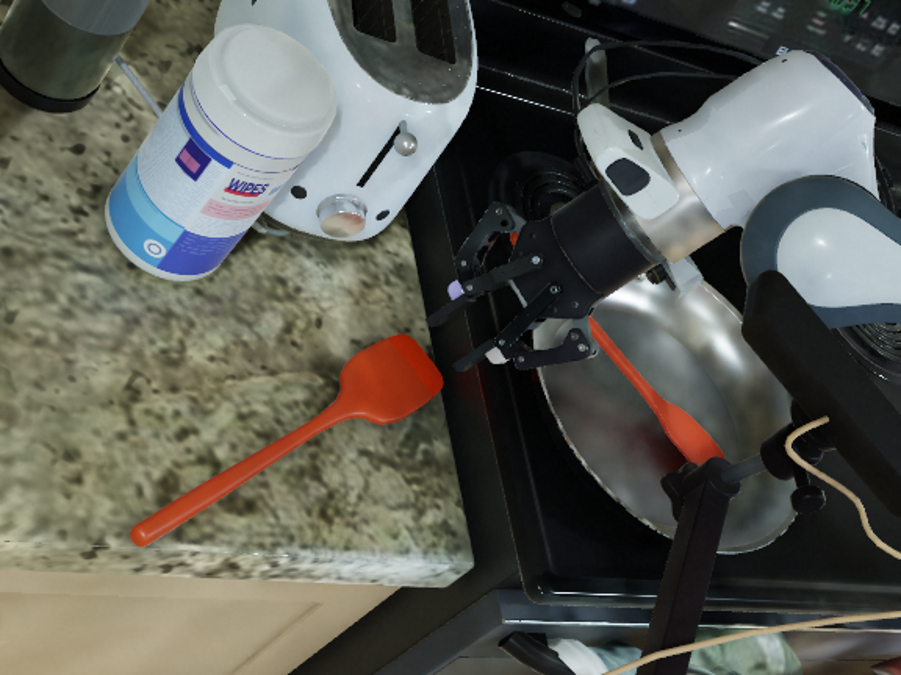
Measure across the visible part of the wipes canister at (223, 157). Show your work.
Physical size ≈ 10.2 cm
Edge pixels: (161, 116), (276, 193)
Size in the image = √((276 - 161)² + (193 - 116)²) = 138 px
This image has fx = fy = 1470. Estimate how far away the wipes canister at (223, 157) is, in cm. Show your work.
Depth = focal length · physical size / size in the image = 1470 · 10.2 / 138 = 108.7 cm
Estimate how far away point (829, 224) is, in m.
0.934
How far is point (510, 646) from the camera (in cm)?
122.1
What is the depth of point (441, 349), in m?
1.324
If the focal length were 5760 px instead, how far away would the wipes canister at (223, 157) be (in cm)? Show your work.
Depth = focal length · physical size / size in the image = 5760 · 10.2 / 138 = 425.7 cm
